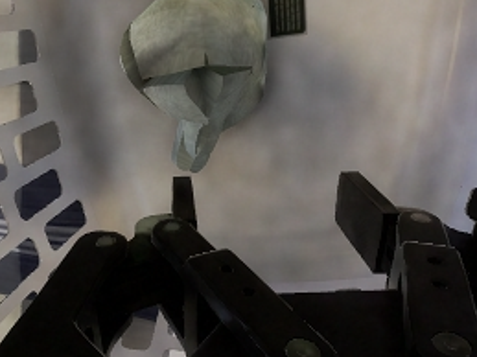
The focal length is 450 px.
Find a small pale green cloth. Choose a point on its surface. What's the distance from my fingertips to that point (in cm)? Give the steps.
Where the fingertips would meet: at (263, 194), depth ≈ 17.6 cm
Small pale green cloth: at (214, 83), depth ≈ 26.9 cm
Ahead = object depth − fingertip depth = 26.9 − 17.6 = 9.3 cm
Right of the fingertips ≈ -1.3 cm
Down from the fingertips ≈ -6.3 cm
Distance = √(ahead² + right² + down²) = √(9.3² + (-1.3)² + (-6.3)²) = 11.3 cm
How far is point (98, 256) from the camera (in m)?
0.113
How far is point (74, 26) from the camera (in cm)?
33.7
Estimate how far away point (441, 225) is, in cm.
12.2
